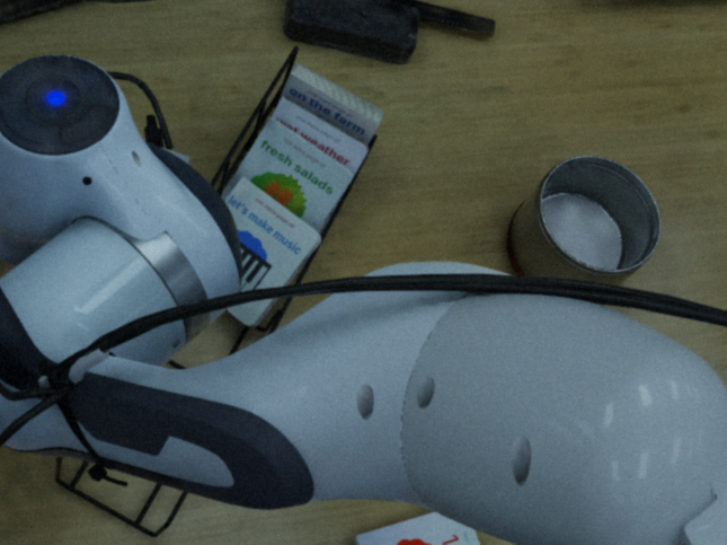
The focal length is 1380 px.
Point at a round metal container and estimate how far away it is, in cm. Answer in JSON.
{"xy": [579, 237], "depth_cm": 126.5}
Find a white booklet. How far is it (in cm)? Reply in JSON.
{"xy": [292, 115], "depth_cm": 119.8}
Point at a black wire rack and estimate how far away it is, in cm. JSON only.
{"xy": [271, 88], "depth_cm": 115.9}
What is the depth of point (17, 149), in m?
0.729
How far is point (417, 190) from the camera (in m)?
1.279
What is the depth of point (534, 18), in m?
1.395
